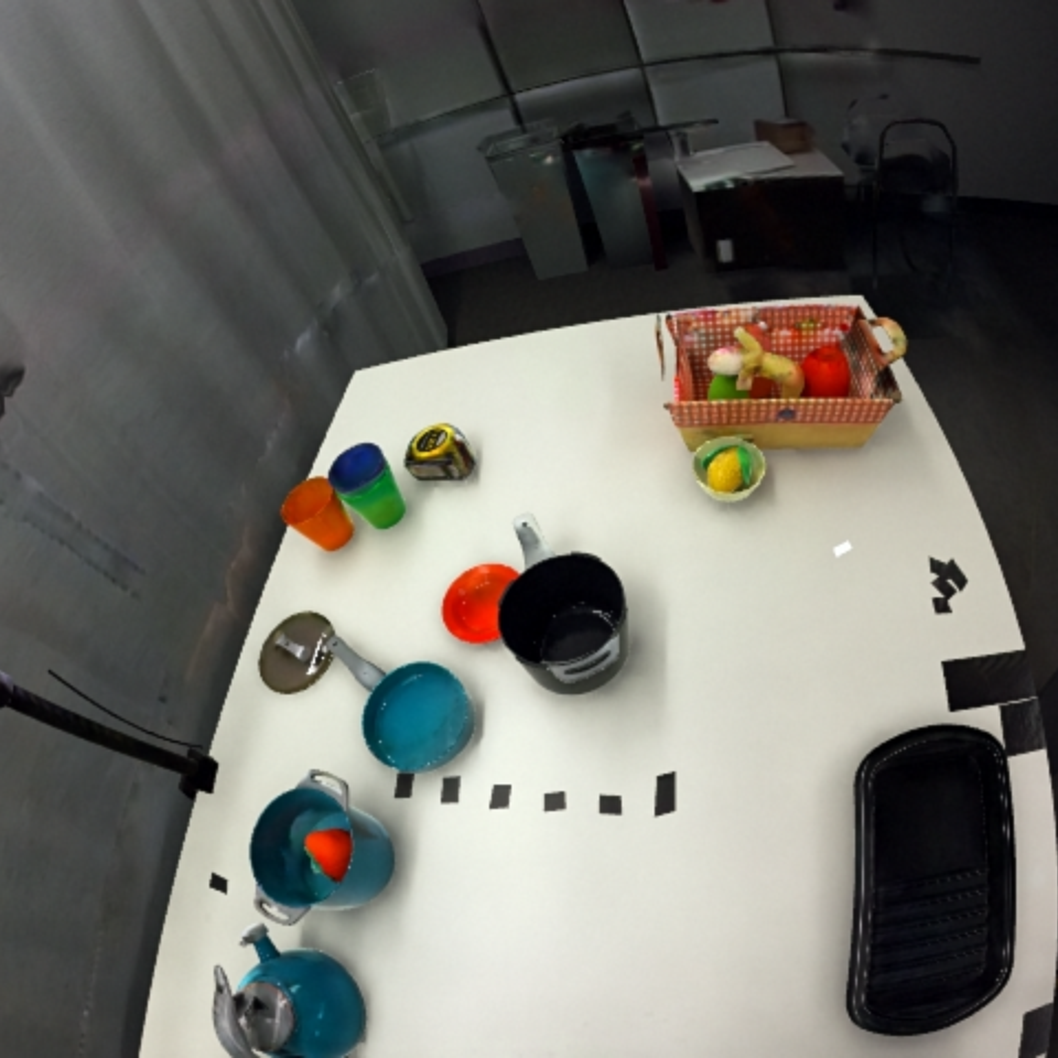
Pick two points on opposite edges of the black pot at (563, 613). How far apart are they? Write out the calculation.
True size ≈ 12.1 cm
Opposite edges: (498, 603), (625, 603)
Size in pixels = 625 - 498 = 127 px
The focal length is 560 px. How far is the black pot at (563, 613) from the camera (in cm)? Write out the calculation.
Depth = focal length × true size / size in pixels = 560 × 12.1 / 127 = 53.4 cm
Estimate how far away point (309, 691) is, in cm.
61.7
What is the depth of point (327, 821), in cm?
50.8
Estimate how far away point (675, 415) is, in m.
0.56
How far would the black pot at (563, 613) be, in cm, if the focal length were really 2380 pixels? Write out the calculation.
Depth = focal length × true size / size in pixels = 2380 × 12.1 / 127 = 226.8 cm
